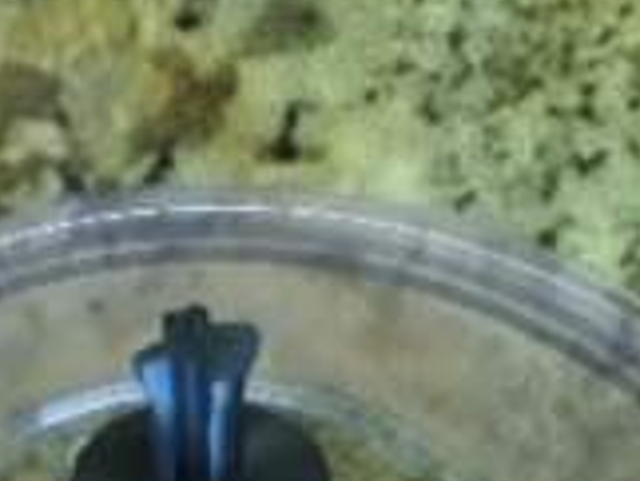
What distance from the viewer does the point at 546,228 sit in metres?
0.24

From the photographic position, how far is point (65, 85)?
241mm

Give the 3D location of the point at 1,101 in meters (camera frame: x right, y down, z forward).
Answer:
(-0.049, -0.021, 0.240)

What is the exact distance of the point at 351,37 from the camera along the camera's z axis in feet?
0.81

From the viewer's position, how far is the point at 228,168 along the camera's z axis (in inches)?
9.50

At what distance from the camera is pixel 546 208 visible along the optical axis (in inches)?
9.64

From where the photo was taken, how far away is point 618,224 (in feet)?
0.81

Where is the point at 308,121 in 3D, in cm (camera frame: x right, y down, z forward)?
(-0.2, -1.8, 24.4)

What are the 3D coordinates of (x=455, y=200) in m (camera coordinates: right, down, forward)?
(0.020, -0.006, 0.244)

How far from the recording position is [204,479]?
0.16 m

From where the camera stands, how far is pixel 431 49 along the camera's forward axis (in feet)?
0.81

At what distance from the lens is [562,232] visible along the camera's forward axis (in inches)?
9.62
